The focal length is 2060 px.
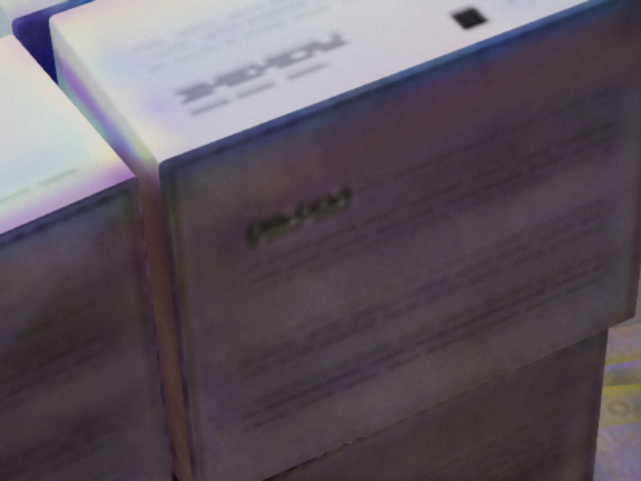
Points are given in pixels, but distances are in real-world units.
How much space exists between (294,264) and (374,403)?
48 mm

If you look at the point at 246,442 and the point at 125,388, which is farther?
the point at 246,442

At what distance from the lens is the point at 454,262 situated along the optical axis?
0.38 meters

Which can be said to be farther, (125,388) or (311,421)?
(311,421)

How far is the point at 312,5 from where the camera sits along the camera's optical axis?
360 mm

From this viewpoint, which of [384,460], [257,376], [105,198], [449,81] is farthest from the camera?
[384,460]

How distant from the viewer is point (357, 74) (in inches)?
13.63

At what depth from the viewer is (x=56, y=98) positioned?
34.4 centimetres

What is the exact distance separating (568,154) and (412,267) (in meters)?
0.04

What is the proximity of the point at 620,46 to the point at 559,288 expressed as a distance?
0.06m

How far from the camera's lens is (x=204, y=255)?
34.9 centimetres

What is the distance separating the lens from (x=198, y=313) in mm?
357

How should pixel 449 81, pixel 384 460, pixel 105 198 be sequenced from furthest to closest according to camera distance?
pixel 384 460 > pixel 449 81 > pixel 105 198

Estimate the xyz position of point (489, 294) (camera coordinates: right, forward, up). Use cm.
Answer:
(3.2, 39.6, -1.0)

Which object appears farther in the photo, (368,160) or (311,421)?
(311,421)

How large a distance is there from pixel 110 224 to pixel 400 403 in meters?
0.09

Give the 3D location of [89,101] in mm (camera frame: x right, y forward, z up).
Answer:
(-40, 355, 24)

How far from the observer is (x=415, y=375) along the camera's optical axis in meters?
0.40

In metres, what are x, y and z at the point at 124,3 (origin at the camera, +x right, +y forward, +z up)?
(-0.035, 0.362, 0.042)

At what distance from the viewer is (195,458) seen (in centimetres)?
38.2

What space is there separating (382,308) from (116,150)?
0.204ft

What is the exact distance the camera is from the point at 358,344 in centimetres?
38.5
